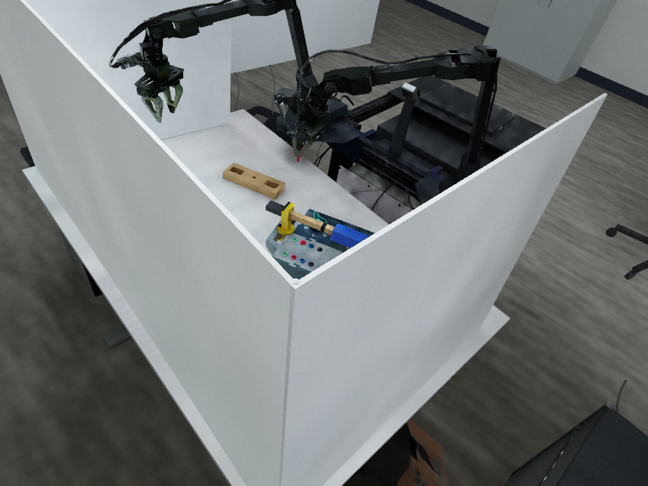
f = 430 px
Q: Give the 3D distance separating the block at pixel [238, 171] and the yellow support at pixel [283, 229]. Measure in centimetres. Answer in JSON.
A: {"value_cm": 37.9}
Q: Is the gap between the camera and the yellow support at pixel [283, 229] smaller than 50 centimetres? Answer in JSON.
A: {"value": false}
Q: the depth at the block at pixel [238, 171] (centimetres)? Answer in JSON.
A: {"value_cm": 138.7}
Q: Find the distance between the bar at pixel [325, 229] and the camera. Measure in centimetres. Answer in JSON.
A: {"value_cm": 105.2}
